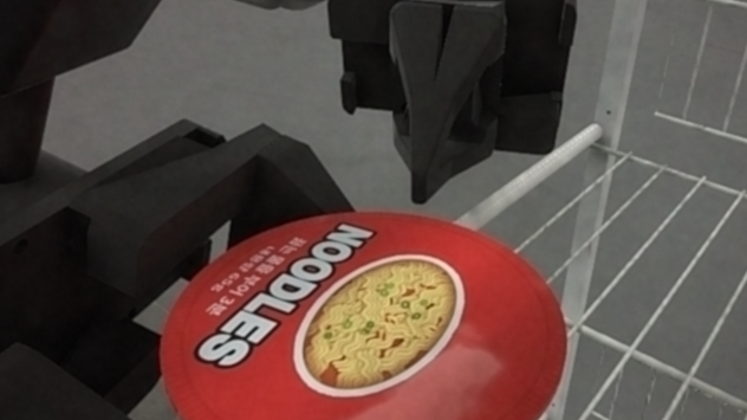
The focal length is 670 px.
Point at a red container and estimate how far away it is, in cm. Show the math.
Location: (383, 318)
Opposite edges: (162, 375), (562, 375)
Span in the image = 562 - 162 = 400 px
True span ≈ 8.5 cm
Distance = focal length · true span / span in the image = 670 · 8.5 / 400 = 14.2 cm
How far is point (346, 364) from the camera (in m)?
0.144
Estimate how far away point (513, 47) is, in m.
0.292
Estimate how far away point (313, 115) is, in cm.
186.9
